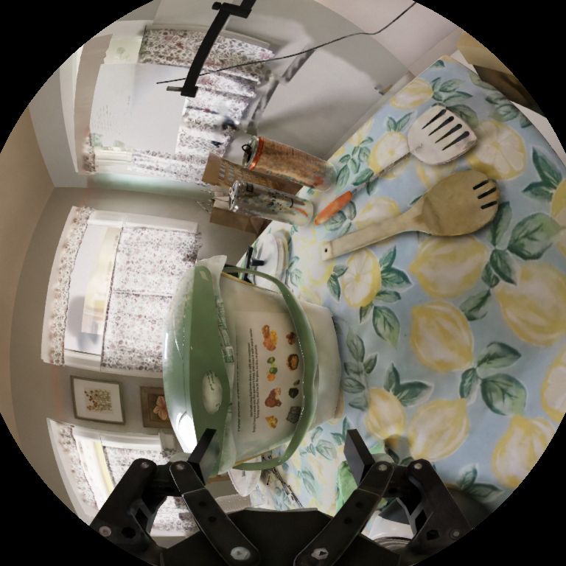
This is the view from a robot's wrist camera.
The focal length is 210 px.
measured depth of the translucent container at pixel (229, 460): 7.1 in.
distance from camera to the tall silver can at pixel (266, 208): 13.7 in.
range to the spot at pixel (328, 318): 12.2 in.
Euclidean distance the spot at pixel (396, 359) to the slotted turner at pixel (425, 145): 10.1 in.
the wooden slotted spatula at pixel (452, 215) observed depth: 6.3 in.
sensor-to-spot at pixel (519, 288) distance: 4.0 in.
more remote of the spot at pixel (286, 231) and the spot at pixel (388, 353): The spot at pixel (286, 231).
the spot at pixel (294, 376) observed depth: 9.5 in.
